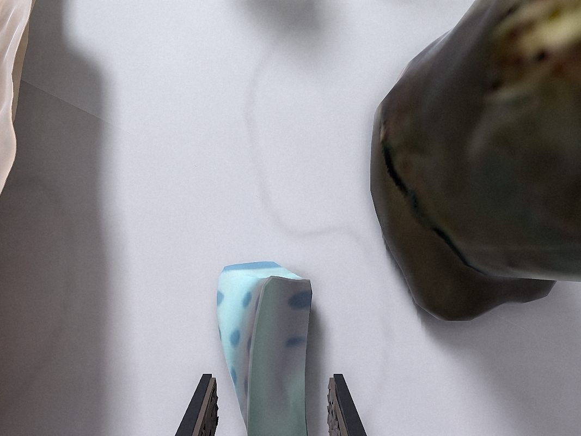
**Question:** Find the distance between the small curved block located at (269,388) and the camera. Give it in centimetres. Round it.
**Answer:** 14 centimetres

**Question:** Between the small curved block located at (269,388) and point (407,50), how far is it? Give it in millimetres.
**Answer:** 223 millimetres

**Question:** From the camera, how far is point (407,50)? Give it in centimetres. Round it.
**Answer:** 20 centimetres

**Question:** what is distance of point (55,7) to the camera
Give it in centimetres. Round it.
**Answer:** 19 centimetres

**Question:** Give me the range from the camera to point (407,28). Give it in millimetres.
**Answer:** 203 millimetres

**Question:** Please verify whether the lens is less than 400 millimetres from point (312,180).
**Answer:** yep

